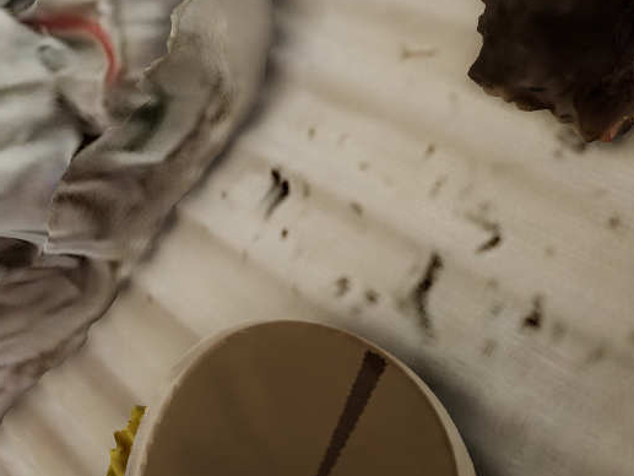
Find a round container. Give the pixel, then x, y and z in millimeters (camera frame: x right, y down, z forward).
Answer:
[285, 450], at (-7, 44, 130)

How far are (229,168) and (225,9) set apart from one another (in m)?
0.05

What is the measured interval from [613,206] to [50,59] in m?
0.17

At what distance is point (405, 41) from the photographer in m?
0.20

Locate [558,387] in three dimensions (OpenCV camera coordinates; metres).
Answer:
(0.059, 0.037, 0.150)

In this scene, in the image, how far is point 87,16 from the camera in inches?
7.29

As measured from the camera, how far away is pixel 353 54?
0.665 ft

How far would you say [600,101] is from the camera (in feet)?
0.51

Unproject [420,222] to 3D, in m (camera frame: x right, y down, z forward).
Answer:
(0.028, -0.004, 0.177)

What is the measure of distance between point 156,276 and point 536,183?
0.13 m

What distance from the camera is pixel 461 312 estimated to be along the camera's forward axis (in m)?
0.17

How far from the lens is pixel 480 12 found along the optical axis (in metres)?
0.19

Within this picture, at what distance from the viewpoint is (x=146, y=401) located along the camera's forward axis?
0.21 m

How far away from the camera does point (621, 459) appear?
13.8cm
